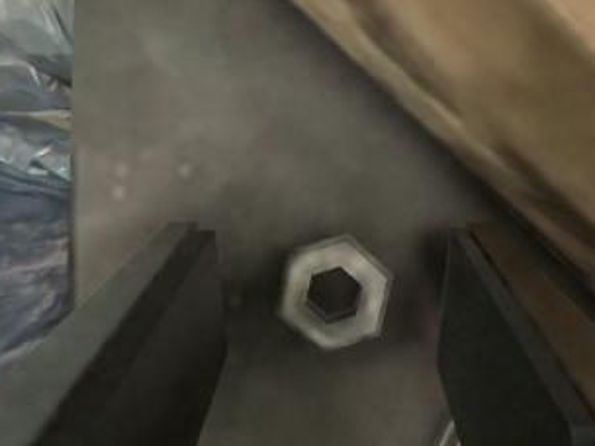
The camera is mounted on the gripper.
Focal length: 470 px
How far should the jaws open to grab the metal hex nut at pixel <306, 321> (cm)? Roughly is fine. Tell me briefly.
Best guess: 2 cm.

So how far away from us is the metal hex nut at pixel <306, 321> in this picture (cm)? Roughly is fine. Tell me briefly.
About 8 cm from the camera.

